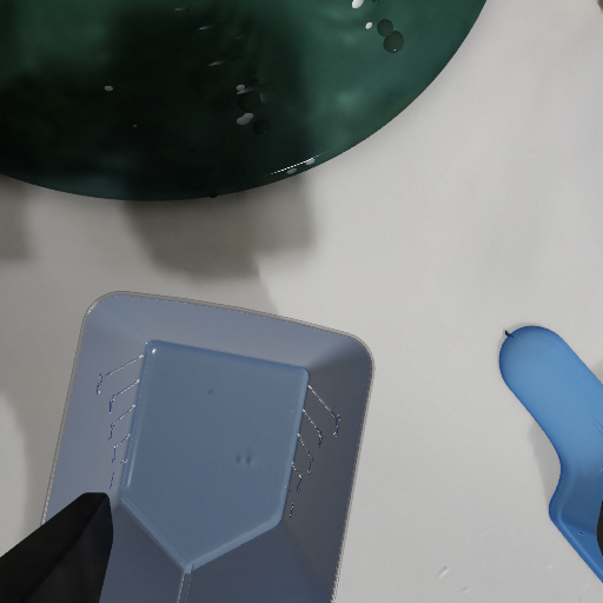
Image up/down needed from the gripper's centerline for point column 452, row 204: up
finger alignment to point column 557, row 279: 7.7 centimeters right, 0.4 centimeters up
L/R of point column 25, row 496 w.r.t. gripper: left
point column 557, row 279 forward distance from tips along the tool axis: 11.5 centimeters
remaining stroke from the gripper tips to point column 25, row 496: 7.2 centimeters
